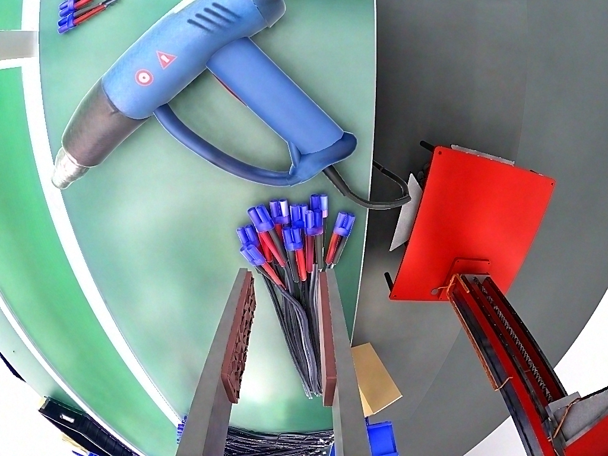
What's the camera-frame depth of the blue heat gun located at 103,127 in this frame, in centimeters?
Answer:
~17.5 centimeters
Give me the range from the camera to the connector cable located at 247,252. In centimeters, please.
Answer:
~28.5 centimeters
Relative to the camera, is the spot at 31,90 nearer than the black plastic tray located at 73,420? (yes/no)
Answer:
yes
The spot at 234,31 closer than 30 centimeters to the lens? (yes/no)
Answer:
yes
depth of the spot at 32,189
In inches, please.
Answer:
~10.9 inches
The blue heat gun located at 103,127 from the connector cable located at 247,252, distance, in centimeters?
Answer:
~18.1 centimeters
